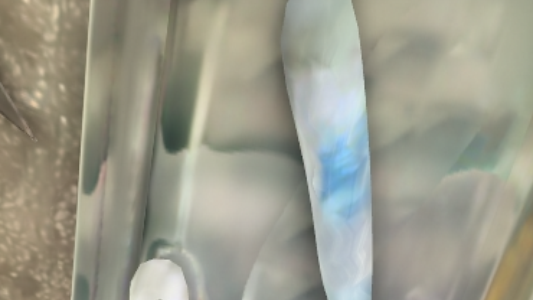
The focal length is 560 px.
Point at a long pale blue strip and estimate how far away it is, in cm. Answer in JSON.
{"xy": [314, 48], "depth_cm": 21.4}
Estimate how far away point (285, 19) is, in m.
0.22
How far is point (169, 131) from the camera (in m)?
0.24
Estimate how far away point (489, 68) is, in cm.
22.5
